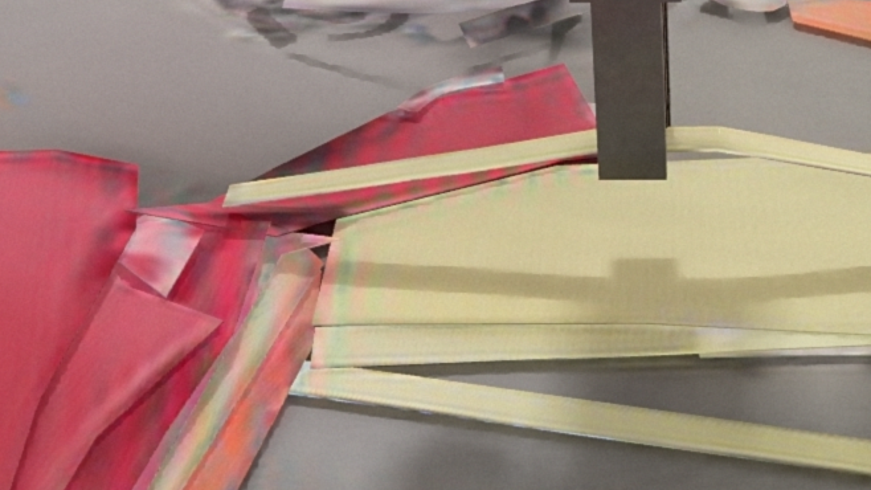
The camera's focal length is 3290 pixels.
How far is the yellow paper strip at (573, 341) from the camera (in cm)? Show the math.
Actual size ≈ 12.3 cm
Opposite edges: (312, 348), (845, 334)
Apparent size = √((845 − 312)² + (348 − 334)²) = 533 px
Depth = focal length × actual size ÷ apparent size = 3290 × 12.3 ÷ 533 = 75.9 cm
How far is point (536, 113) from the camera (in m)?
0.861
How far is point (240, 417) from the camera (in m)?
0.735
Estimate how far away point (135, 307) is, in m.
0.762
